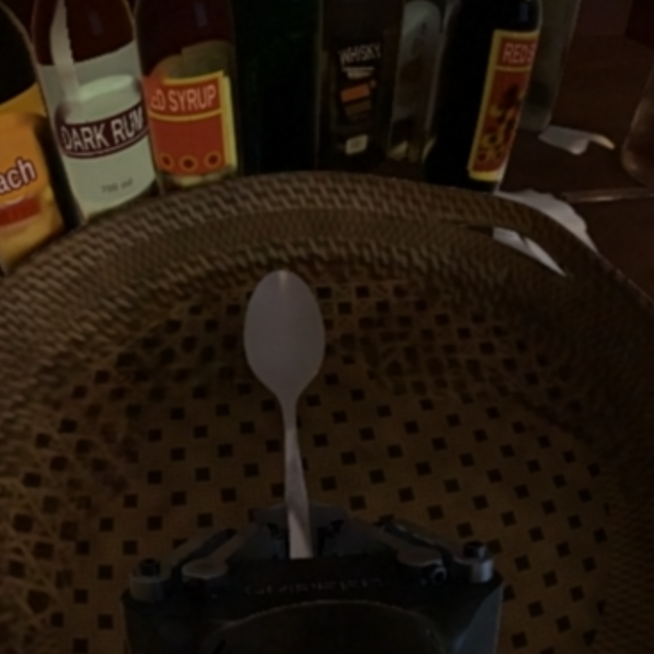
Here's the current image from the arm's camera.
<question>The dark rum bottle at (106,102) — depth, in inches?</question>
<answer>The camera is 10.7 inches from the dark rum bottle at (106,102).</answer>
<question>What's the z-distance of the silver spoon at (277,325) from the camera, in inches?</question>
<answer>I'd say 10.8 inches.</answer>
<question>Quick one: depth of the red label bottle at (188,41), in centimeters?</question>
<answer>27.0 centimeters.</answer>
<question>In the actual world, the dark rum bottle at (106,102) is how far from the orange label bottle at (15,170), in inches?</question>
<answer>The distance is about 2.9 inches.</answer>
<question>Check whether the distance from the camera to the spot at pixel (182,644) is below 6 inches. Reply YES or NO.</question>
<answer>YES</answer>
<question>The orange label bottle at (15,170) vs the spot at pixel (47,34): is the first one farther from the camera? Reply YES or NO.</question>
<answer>YES</answer>
